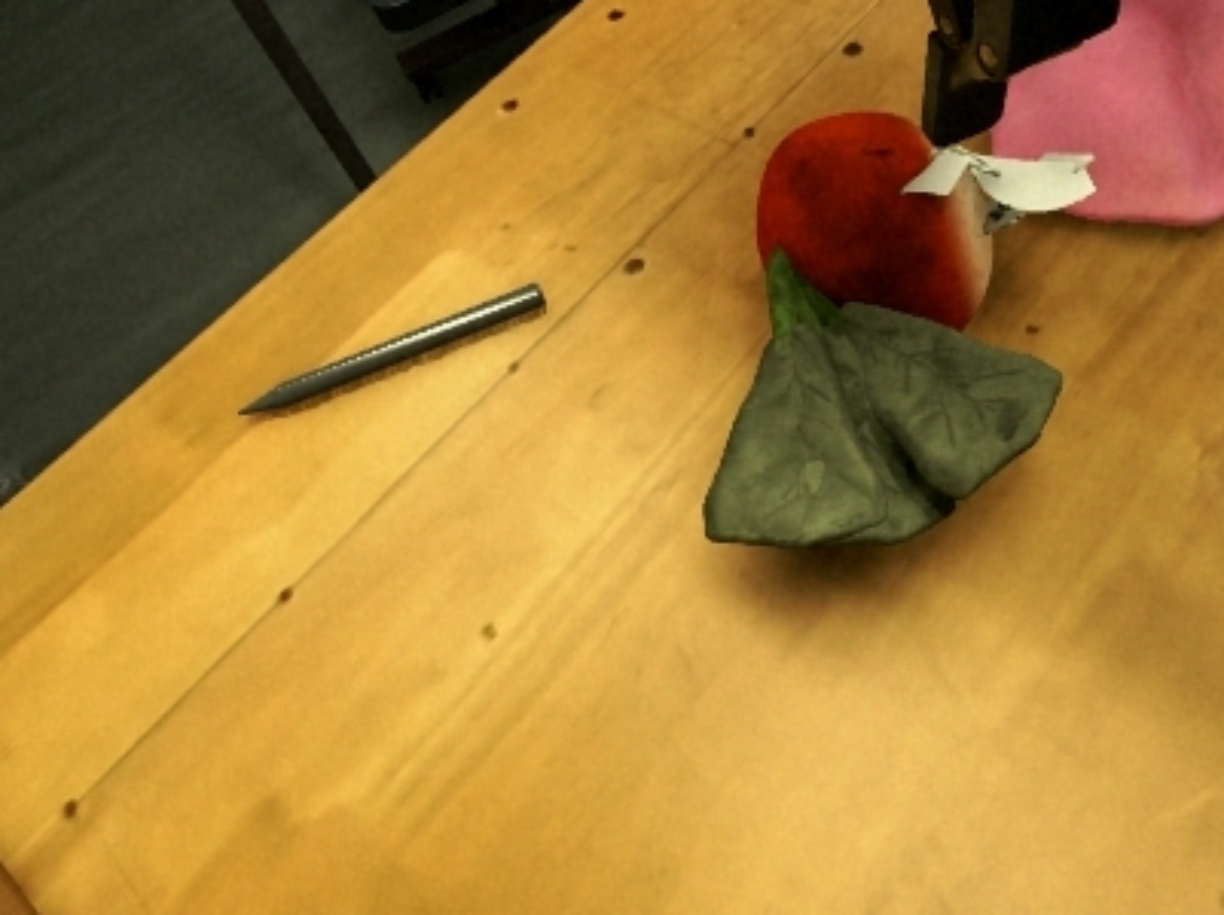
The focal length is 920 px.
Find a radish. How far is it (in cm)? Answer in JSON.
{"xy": [892, 263], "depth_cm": 31.1}
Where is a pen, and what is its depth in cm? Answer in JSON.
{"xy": [532, 300], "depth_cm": 40.1}
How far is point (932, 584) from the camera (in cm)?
31.8
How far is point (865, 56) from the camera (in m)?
0.449
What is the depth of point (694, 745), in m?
0.306
